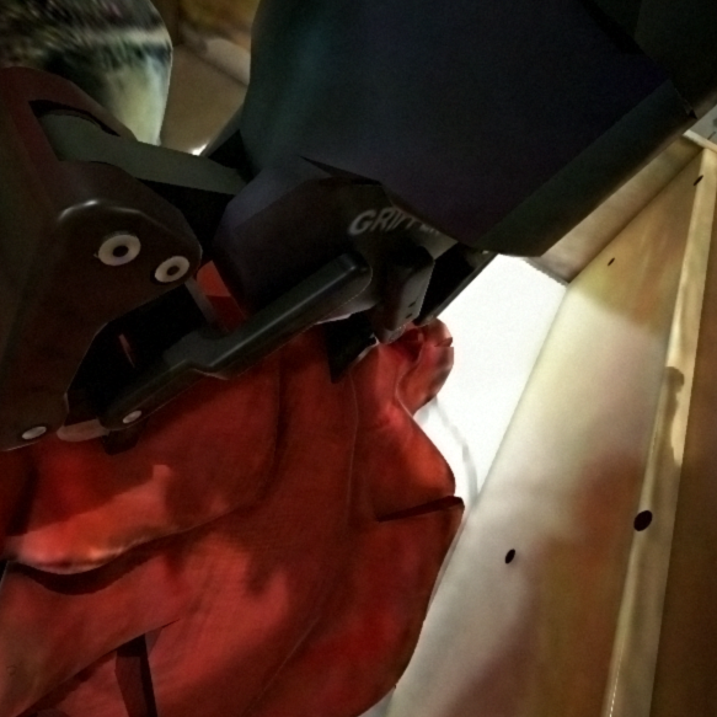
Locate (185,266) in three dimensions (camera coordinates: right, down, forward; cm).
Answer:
(-2.6, -1.4, 6.6)

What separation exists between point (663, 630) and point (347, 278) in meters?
0.126

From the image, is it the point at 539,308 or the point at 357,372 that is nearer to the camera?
the point at 357,372

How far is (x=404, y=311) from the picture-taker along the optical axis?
0.445 ft

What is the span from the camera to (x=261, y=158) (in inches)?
2.85

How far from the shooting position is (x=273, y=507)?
166 millimetres

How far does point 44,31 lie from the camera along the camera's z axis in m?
0.255

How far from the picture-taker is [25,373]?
6.7 cm

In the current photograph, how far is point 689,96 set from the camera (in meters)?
0.060

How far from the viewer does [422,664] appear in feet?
0.701

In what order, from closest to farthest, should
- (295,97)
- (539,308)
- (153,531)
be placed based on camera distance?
(295,97) → (153,531) → (539,308)

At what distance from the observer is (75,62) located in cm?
27.1

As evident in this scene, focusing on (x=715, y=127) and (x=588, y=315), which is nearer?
(x=588, y=315)

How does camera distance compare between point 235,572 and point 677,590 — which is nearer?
point 677,590

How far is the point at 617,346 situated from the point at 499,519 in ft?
0.357

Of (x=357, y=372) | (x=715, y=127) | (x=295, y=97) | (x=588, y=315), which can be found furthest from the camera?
(x=715, y=127)

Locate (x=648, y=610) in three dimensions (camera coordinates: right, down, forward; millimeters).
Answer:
(80, 69, 126)

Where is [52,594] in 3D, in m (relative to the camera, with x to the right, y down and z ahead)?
(-0.078, 0.060, 0.114)

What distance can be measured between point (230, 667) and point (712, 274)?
0.265 meters

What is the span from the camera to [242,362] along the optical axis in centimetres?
9.8

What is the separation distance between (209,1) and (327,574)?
503 millimetres

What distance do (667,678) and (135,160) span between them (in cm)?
16.1

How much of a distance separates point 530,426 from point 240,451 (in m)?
0.200
